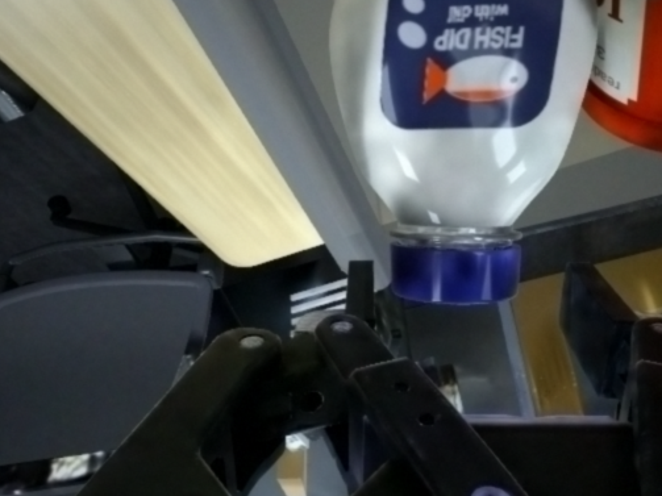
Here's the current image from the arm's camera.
| distant one of the point at (556, 87), the point at (59, 224) | The point at (59, 224) |
| range to the point at (173, 480) | 8.3 centimeters |
| estimated depth of the point at (141, 463) | 8.6 centimeters |
| the point at (41, 134) camera range | 164.9 centimeters |
| the point at (259, 245) ↔ the point at (531, 142) distance | 25.4 centimeters |
| the point at (531, 142) distance from viewpoint | 15.9 centimeters |
| lens-to-point at (259, 245) distance | 38.9 centimeters |
| true distance the point at (41, 134) to the point at (556, 87) | 173.8 centimeters |
